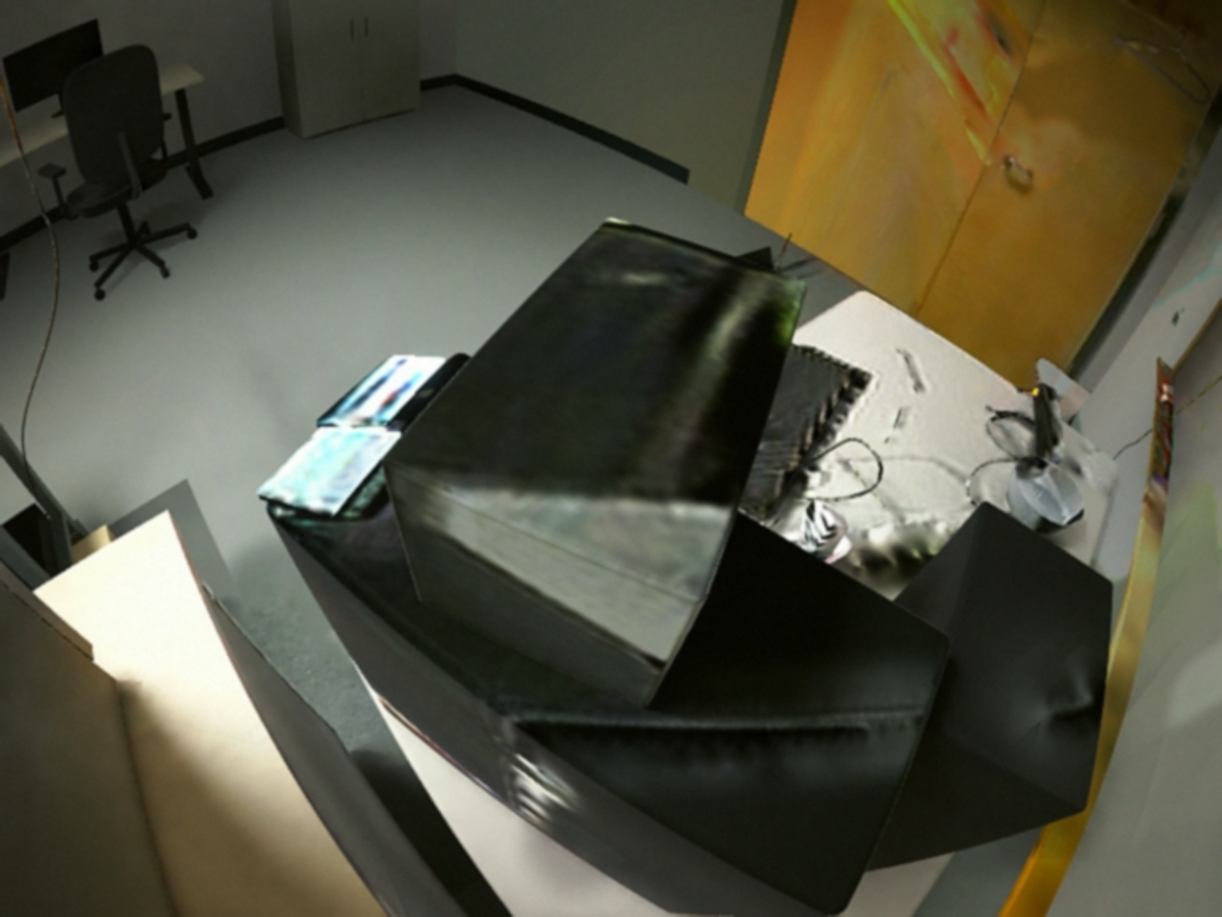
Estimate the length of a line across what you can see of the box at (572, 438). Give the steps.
Physical size: about 12.8 cm
Edges: (440, 390), (741, 500)
Apparent size = sqrt((741 - 440)^2 + (500 - 390)^2) = 320 px
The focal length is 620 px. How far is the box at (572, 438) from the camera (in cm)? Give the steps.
Depth = focal length * physical size / apparent size = 620 * 12.8 / 320 = 24.8 cm
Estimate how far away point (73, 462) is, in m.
1.595
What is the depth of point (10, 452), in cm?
107.2
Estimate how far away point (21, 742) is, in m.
0.256
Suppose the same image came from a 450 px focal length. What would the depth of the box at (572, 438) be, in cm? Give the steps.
Depth = focal length * physical size / apparent size = 450 * 12.8 / 320 = 18.0 cm
